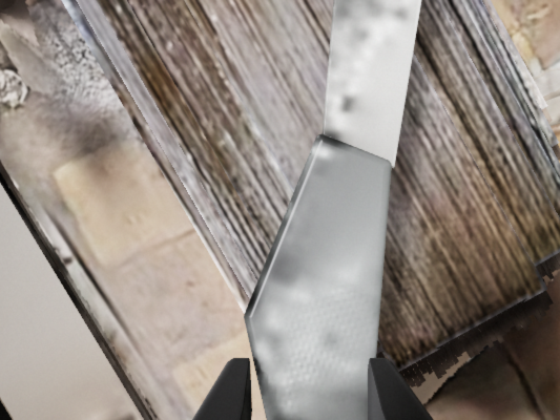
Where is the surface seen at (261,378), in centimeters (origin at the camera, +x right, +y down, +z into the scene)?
(-0.3, 2.6, 12.6)

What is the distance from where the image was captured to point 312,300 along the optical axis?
0.412ft

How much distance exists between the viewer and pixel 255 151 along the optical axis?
6.97 inches

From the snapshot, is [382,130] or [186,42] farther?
[186,42]

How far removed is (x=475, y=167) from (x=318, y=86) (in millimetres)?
36

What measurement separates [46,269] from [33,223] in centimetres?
1.7

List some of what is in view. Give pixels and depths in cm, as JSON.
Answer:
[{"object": "grey knife", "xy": [306, 263], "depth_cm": 12.6}]

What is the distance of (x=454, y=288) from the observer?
0.167m

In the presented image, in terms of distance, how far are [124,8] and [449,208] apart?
0.087 meters

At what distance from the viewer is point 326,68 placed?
16.6 centimetres

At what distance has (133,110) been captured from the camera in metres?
0.203

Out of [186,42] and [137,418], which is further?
[137,418]

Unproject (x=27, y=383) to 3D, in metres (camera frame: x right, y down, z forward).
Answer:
(-0.076, 0.053, 0.245)

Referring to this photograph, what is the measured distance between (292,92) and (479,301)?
58mm

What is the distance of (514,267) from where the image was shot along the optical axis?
0.546ft

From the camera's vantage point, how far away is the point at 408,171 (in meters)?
0.166

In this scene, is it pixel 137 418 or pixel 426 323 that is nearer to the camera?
pixel 426 323

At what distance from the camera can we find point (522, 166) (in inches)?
6.90
